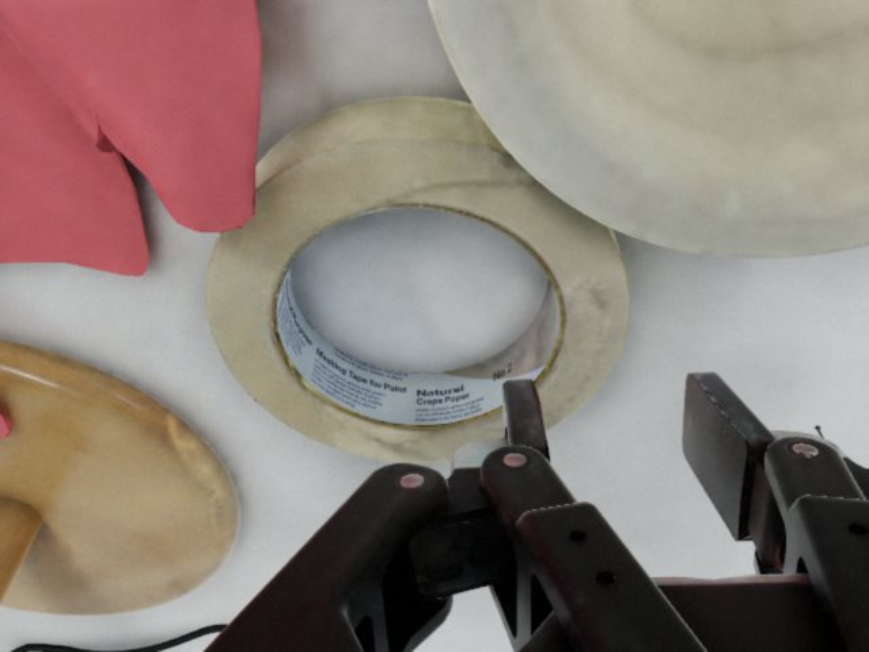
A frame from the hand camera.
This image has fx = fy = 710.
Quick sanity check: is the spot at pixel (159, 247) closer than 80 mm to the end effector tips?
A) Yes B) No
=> B)
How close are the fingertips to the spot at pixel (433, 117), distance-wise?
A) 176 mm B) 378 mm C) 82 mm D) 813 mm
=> C)
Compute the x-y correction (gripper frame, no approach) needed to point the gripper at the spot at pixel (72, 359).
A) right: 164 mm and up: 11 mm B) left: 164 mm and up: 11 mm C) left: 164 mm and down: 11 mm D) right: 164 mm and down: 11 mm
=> C)
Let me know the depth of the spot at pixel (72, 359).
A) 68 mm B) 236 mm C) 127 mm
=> B)
